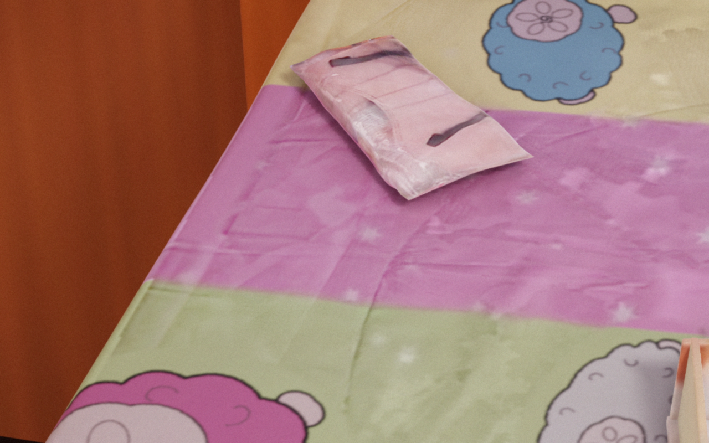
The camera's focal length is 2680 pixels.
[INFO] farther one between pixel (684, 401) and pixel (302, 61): pixel (302, 61)
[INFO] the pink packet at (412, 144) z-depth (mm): 964
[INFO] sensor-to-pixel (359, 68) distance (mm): 1004
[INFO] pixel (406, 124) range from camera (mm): 973
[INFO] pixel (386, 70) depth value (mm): 1003
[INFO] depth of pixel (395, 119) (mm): 976
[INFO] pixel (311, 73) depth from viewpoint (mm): 1008
